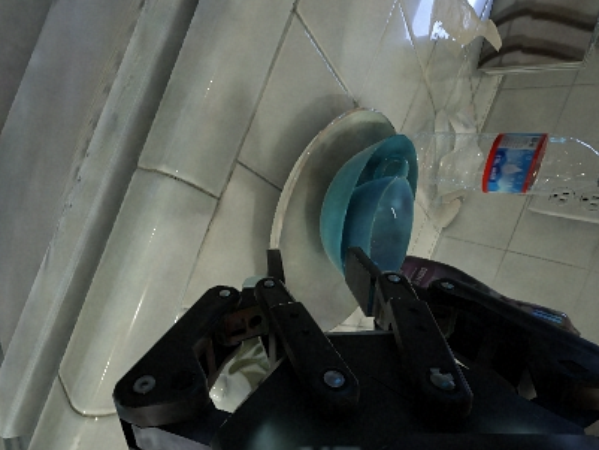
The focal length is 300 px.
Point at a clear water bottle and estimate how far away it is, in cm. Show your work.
Location: (554, 156)
Edges: (513, 133), (513, 192)
Span in the image = 192 - 133 = 59 px
True span ≈ 6.1 cm
Distance = focal length × true span / span in the image = 300 × 6.1 / 59 = 31.0 cm
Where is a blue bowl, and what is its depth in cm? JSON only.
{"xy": [369, 163], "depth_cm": 30.4}
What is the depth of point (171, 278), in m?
0.196
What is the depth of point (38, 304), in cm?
24.0
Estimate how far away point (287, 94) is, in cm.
22.5
